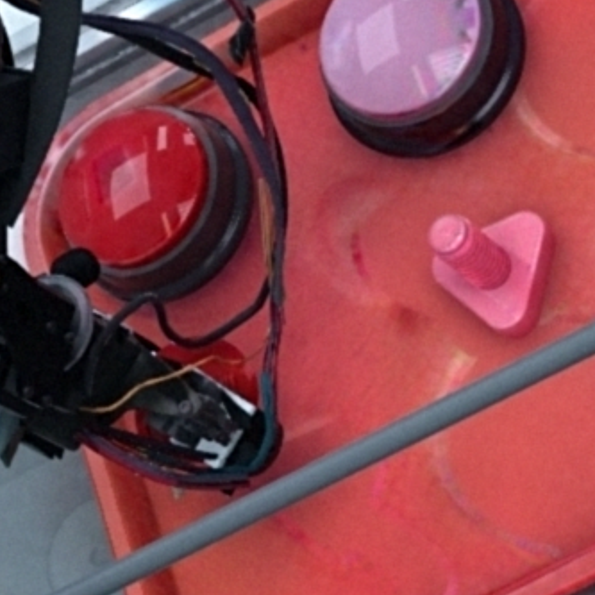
Guess how far the red button at pixel <188, 209> is from the lens. Report lengths in meters. Answer in a sentence.
=> From the lens, the red button at pixel <188, 209> is about 1.10 meters away.
depth from camera for the pink button at pixel <456, 25>
Report lengths in meters. Answer in a sentence.
=> From where the picture was taken, the pink button at pixel <456, 25> is about 1.07 meters away.
Tell me how far into the scene the pink toy bolt at pixel <501, 281> sits, measured from the camera. Report lengths in meters. Answer in a sentence.
=> The depth at the pink toy bolt at pixel <501, 281> is 1.04 meters.
